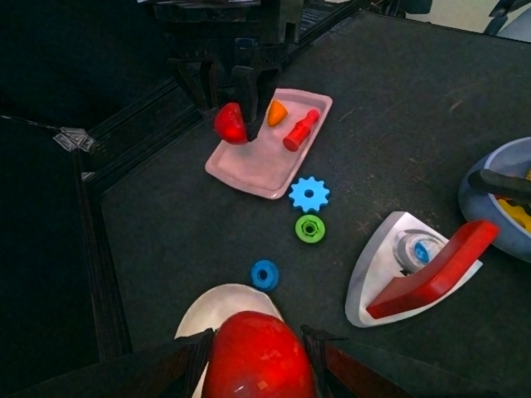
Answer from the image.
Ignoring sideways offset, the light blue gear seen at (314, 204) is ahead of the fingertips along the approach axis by 3.9 inches.
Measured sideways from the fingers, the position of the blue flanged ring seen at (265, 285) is 0.2 inches to the right.
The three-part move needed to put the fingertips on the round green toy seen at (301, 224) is 1.9 inches to the right, 2.5 inches up and 3.6 inches forward.
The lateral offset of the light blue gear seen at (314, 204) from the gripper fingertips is 2.7 inches to the right.
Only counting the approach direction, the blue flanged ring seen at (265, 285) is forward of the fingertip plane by 3.2 inches.
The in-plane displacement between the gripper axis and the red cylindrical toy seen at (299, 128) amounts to 2.2 inches to the right and 8.2 inches up.
